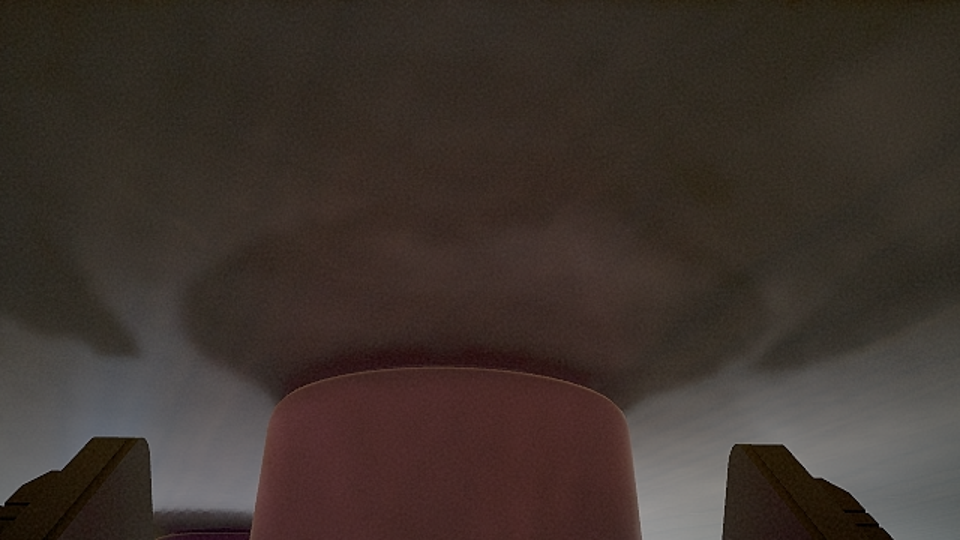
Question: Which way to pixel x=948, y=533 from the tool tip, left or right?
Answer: Confirmed: right.

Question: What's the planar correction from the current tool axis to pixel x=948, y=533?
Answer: Shift 14.5 centimetres right and 6.8 centimetres down.

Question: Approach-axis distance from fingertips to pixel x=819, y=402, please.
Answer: It's 0.6 centimetres.

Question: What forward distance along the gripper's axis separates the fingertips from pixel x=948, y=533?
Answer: 11.5 centimetres or so.

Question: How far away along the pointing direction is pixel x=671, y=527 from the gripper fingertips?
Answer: Looks like 11.3 centimetres.

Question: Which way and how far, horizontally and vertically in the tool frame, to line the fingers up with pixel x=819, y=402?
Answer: Go 6.1 centimetres right and 1.0 centimetres up.

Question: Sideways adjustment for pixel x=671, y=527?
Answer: Maybe 6.4 centimetres right.

